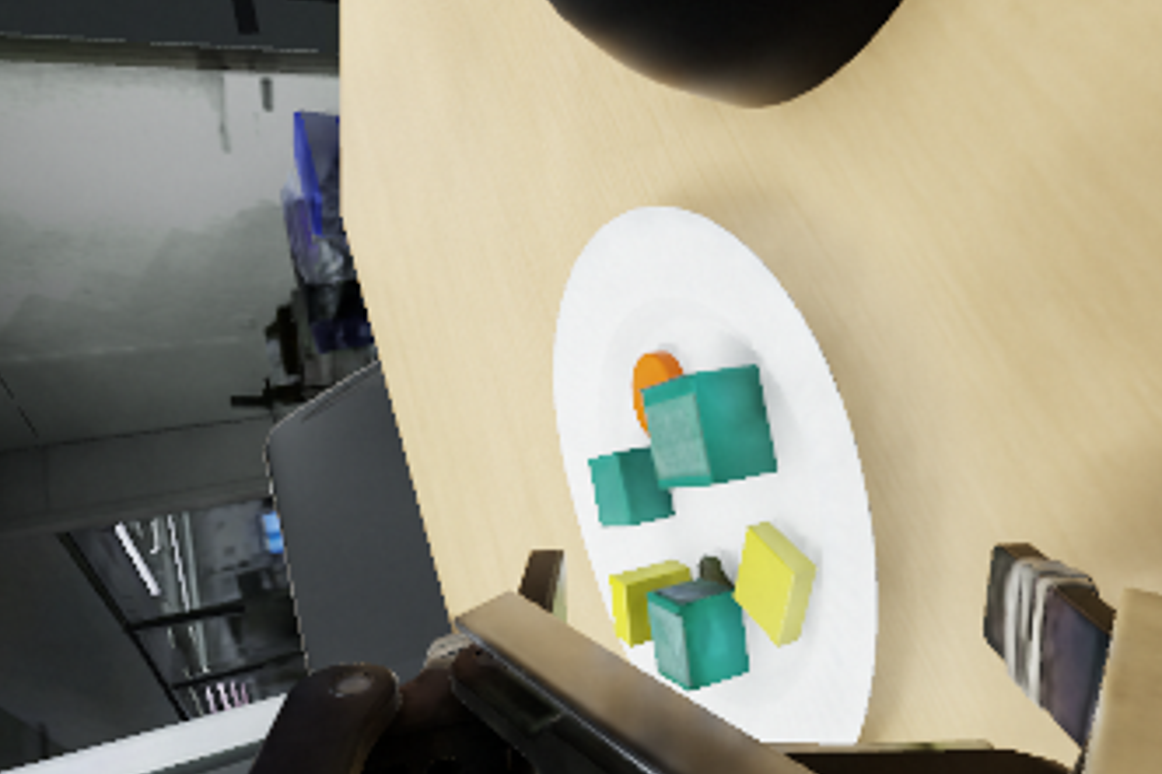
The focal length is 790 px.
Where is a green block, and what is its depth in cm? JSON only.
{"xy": [698, 432], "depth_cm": 25.6}
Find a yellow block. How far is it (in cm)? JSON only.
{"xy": [768, 572], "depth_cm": 26.3}
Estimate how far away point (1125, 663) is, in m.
0.095
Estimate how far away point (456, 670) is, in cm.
10.9
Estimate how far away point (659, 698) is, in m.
0.089
